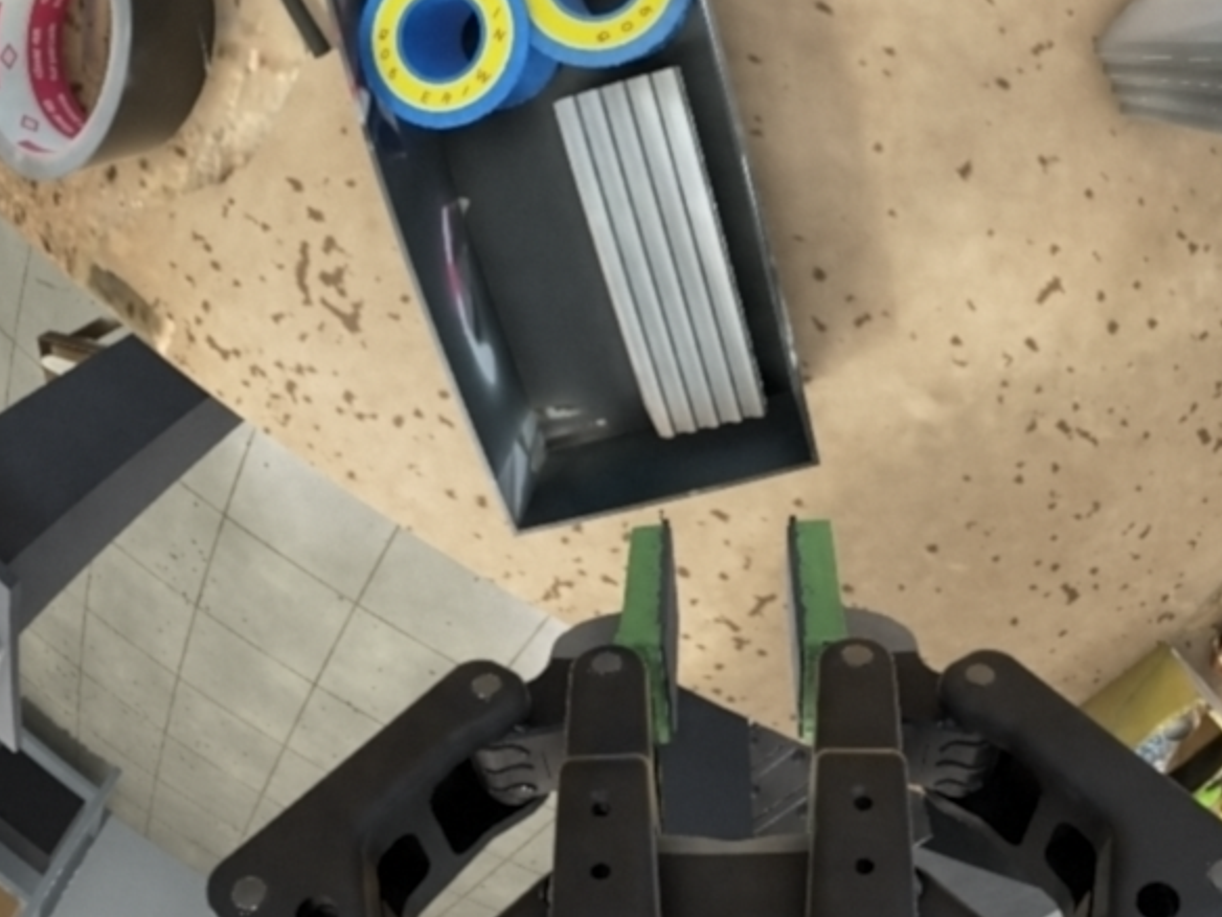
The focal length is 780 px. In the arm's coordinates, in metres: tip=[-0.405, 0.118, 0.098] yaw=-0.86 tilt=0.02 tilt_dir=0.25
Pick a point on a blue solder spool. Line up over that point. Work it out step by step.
Blue solder spool: at (400, 11)
Spot straight below the gripper: (729, 385)
Error right in the image ≈ -0.086 m
Error up in the image ≈ 0.119 m
Image right, in the arm's axes = (cos(yaw), sin(yaw)) = (cos(-0.86), sin(-0.86)) = (0.652, -0.758)
Image up, in the arm's axes = (-sin(yaw), cos(yaw)) = (0.758, 0.652)
Move = error right * image right + error up * image up = -0.086 * (0.652, -0.758) + 0.119 * (0.758, 0.652) = (0.034, 0.143) m
Target = tip + move = (-0.405, 0.118) + (0.034, 0.143) = (-0.371, 0.261) m
Length of the move = sqrt(0.034^2 + 0.143^2) = 0.147 m
Lined up already (within 0.02 m)? 0.147 >= 0.02, so no
